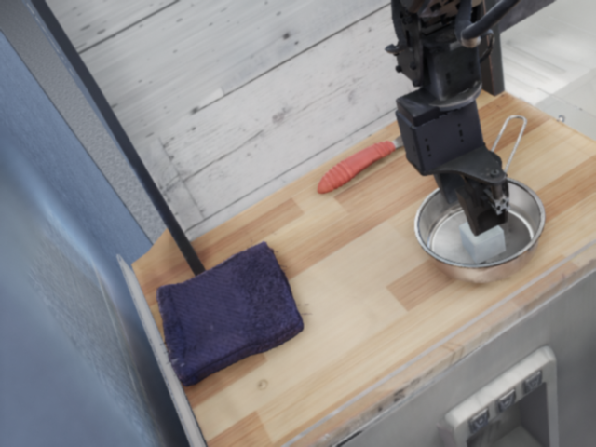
The estimated depth of point x=303, y=397 from the camera is 44.0 cm.
The fork @ x=371, y=153 is at a depth of 57.6 cm.
In this image, the depth of point x=151, y=216 is roughly 163.8 cm.
Of point x=433, y=1 and point x=497, y=372, the more distant from the viewpoint is point x=497, y=372.
The range from the camera to point x=449, y=404 is 51.2 cm.
Seen from the camera, point x=415, y=180 lies at a depth of 55.5 cm.
The direct distance between the fork @ x=371, y=153 and point x=449, y=404 works out to 23.2 cm.
Going straight from point x=151, y=216 to point x=433, y=1 covers 142.7 cm.
